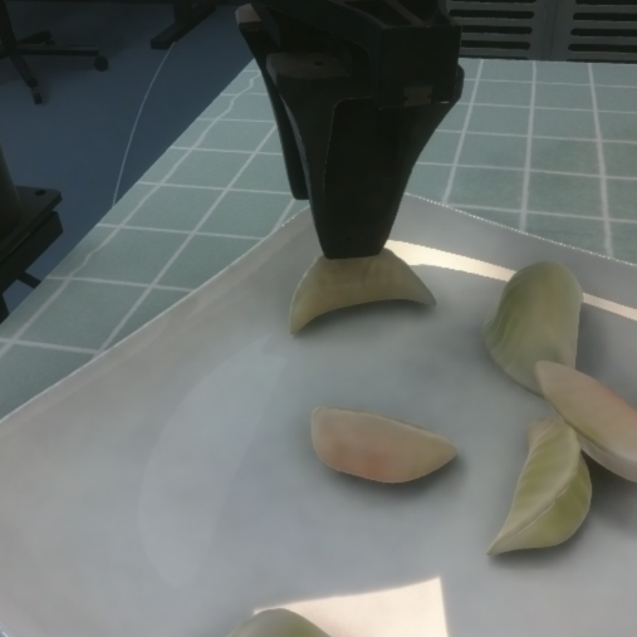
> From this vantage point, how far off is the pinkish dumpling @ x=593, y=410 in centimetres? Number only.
21.3
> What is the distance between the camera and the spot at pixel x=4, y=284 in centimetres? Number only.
32.1
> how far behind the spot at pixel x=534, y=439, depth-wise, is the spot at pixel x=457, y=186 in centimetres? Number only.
15.9
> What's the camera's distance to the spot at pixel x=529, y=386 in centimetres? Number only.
25.0
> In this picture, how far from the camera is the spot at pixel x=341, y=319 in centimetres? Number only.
29.0
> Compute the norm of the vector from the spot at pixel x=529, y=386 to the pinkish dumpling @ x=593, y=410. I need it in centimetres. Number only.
3.8
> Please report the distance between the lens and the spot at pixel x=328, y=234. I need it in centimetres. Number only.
24.8
